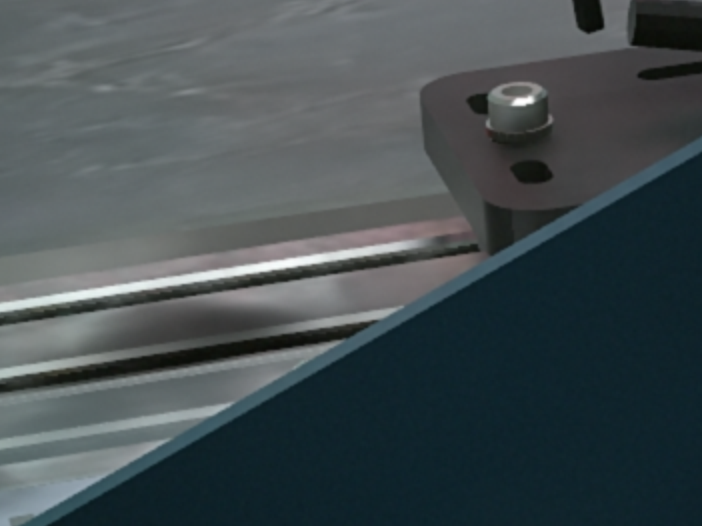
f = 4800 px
The spot at pixel (x=553, y=363) is at a depth of 453 millimeters.
Weighing the spot at pixel (x=365, y=313) against the spot at pixel (x=437, y=355) for camera distance, the nearer is the spot at pixel (x=437, y=355).
The spot at pixel (x=397, y=109) sits 911 millimeters from the camera.
The Euclidean distance from the spot at pixel (x=365, y=313) to the spot at pixel (x=397, y=109) measures 92 millimeters.
Checking the spot at pixel (x=393, y=141) against the spot at pixel (x=395, y=477), the farther from the camera turns out to be the spot at pixel (x=393, y=141).
